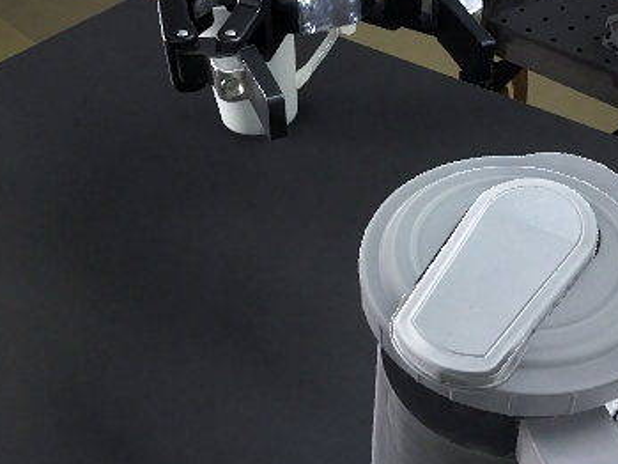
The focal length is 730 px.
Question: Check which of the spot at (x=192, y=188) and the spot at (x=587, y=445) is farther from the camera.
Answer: The spot at (x=192, y=188)

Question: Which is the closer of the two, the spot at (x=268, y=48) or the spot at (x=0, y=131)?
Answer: The spot at (x=268, y=48)

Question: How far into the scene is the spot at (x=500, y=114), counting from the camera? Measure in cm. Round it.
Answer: 63 centimetres

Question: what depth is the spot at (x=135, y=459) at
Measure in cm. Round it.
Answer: 43 centimetres

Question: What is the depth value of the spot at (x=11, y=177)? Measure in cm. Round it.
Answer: 64 centimetres

